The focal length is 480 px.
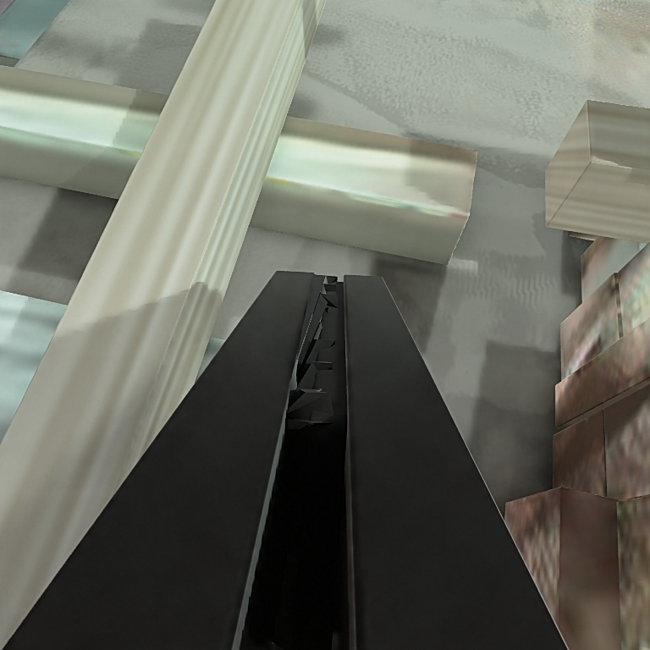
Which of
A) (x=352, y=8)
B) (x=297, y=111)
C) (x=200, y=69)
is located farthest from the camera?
(x=352, y=8)

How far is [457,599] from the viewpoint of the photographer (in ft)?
0.068

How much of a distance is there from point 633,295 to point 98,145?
14.1 centimetres

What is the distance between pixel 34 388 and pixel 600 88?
0.694 feet

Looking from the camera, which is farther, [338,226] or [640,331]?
[338,226]

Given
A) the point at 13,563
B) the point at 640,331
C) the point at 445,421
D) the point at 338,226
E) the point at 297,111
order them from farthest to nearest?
the point at 297,111, the point at 338,226, the point at 640,331, the point at 13,563, the point at 445,421

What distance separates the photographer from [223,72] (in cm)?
11.7

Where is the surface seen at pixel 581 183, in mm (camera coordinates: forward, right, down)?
(104, 56, -31)

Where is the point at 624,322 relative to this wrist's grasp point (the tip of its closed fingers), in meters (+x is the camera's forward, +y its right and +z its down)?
(0.022, 0.066, -0.006)

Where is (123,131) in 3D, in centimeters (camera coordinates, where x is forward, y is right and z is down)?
(13.7, -5.8, -5.5)

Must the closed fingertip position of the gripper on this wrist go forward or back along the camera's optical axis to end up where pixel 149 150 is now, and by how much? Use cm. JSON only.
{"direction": "forward", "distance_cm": 2.3}

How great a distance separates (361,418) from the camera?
0.114 feet

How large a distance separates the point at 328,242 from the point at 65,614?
0.137m

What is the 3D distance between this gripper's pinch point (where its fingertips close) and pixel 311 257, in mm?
70

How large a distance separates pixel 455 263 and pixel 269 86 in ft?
0.241

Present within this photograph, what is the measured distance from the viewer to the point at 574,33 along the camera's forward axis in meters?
0.198

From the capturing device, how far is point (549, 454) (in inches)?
4.84

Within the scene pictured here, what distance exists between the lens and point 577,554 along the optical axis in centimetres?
8.5

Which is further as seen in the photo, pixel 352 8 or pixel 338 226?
pixel 352 8

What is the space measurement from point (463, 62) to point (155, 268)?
159 millimetres

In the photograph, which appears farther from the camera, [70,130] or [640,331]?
[70,130]

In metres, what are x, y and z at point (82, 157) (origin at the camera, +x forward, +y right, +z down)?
(0.141, -0.071, -0.049)

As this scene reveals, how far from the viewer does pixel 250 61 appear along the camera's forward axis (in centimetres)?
11.8

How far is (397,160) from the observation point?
0.133 metres

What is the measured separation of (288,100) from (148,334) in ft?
0.275

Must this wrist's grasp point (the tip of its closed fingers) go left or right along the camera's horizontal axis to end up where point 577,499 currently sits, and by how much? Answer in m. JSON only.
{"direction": "right", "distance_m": 0.047}

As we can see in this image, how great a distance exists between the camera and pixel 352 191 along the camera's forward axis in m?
0.128
